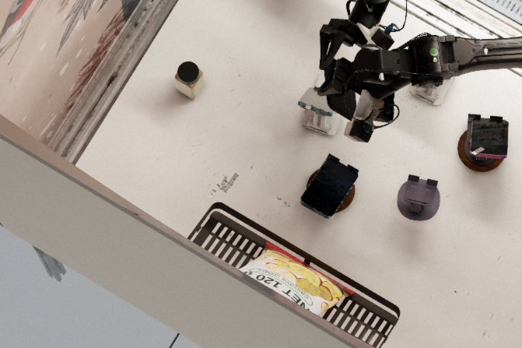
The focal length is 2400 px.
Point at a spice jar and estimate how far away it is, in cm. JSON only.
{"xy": [194, 87], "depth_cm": 471.0}
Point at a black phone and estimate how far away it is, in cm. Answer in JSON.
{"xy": [327, 188], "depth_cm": 462.3}
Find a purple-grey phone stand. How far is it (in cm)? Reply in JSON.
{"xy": [424, 194], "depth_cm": 463.1}
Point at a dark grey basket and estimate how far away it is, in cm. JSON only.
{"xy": [362, 301], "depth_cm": 434.7}
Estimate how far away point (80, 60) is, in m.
4.656
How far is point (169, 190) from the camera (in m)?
4.737
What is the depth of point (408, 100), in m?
4.761
